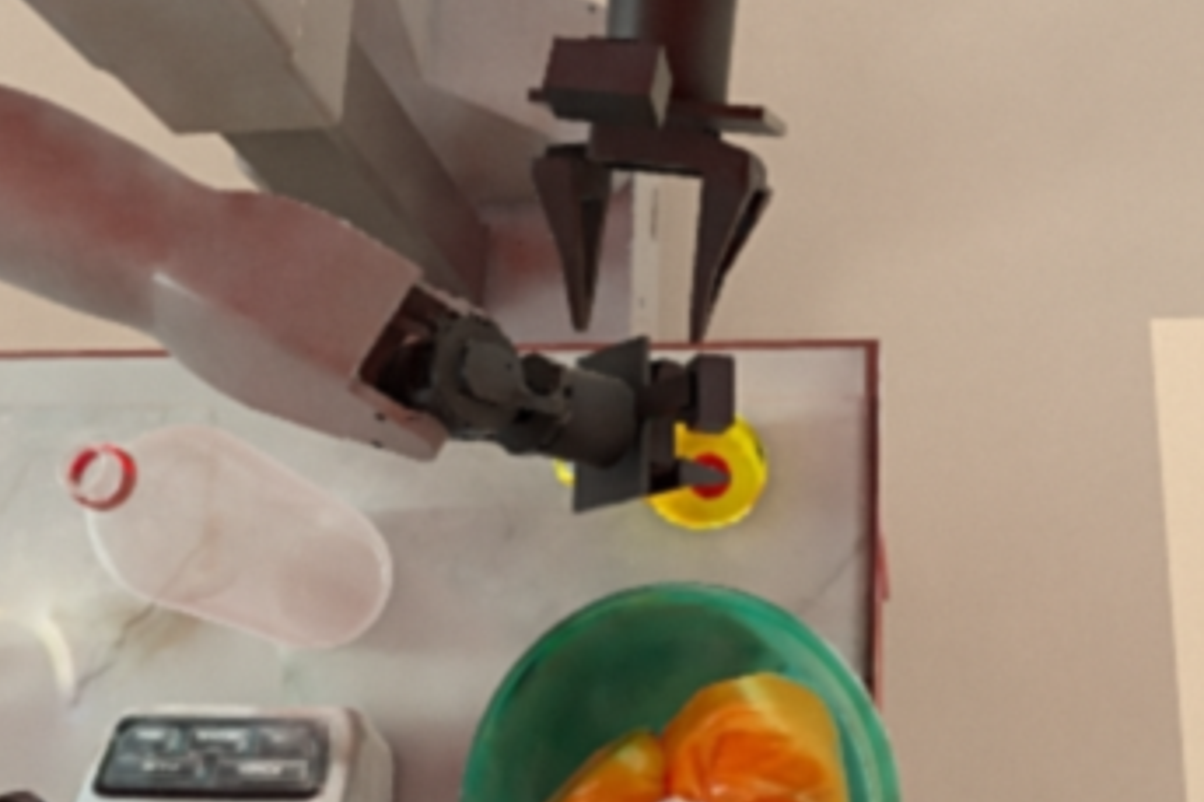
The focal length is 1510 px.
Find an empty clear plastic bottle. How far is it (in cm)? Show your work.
Position in the image: (309, 590)
Edges: (194, 615), (251, 445)
Size in pixels = sqrt((251 - 194)^2 + (615 - 445)^2) = 179 px
Physical size ≈ 10.1 cm
Depth = focal length * physical size / size in pixels = 1510 * 10.1 / 179 = 85.2 cm
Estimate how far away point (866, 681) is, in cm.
99.4
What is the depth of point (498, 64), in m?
1.780
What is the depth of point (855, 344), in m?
1.067
